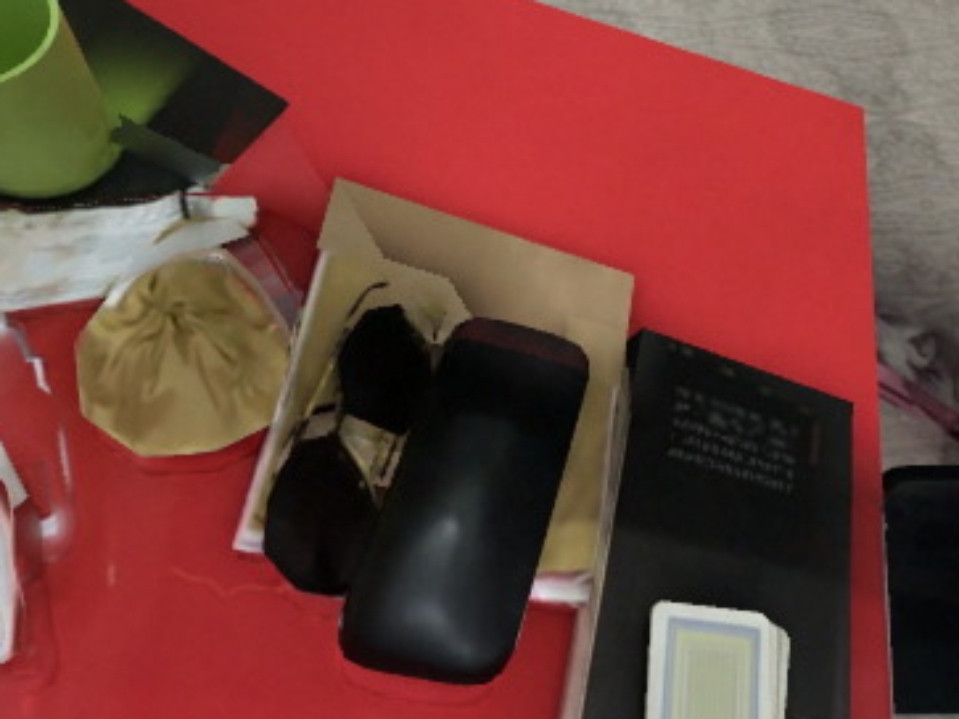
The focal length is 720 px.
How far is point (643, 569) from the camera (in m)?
0.34
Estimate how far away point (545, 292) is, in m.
0.40
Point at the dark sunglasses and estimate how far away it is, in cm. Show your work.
Pixel: (326, 551)
Edges: (291, 586), (397, 304)
Apparent span = √((397 - 291)² + (586 - 304)²) = 301 px
Real span ≈ 13.0 cm
Depth = focal length · real span / apparent span = 720 · 13.0 / 301 = 31.1 cm
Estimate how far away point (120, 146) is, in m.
0.37
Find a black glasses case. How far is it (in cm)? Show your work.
Pixel: (413, 619)
Edges: (415, 679), (512, 322)
Apparent span = √((512 - 415)² + (679 - 322)²) = 370 px
Real span ≈ 15.2 cm
Depth = focal length · real span / apparent span = 720 · 15.2 / 370 = 29.6 cm
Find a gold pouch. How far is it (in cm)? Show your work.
Pixel: (191, 352)
Edges: (136, 272), (223, 446)
Apparent span = √((223 - 136)² + (446 - 272)²) = 195 px
Real span ≈ 8.6 cm
Depth = focal length · real span / apparent span = 720 · 8.6 / 195 = 31.8 cm
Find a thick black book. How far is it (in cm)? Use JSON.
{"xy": [741, 514], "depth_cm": 36.9}
